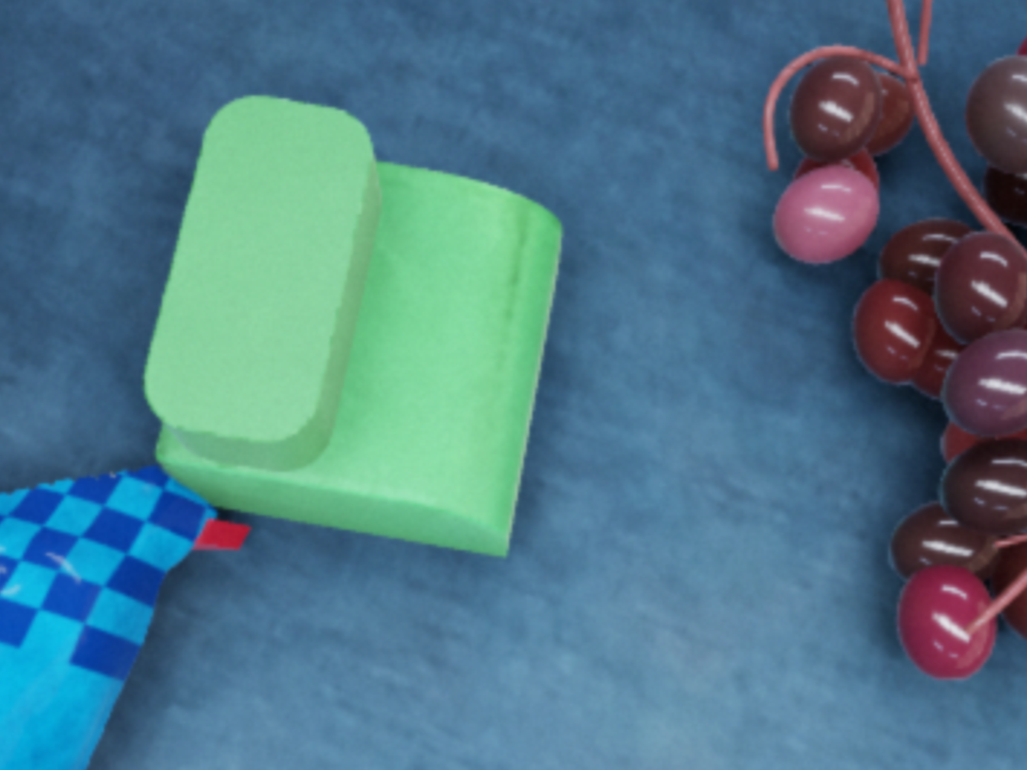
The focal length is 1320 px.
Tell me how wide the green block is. ~0.069 m
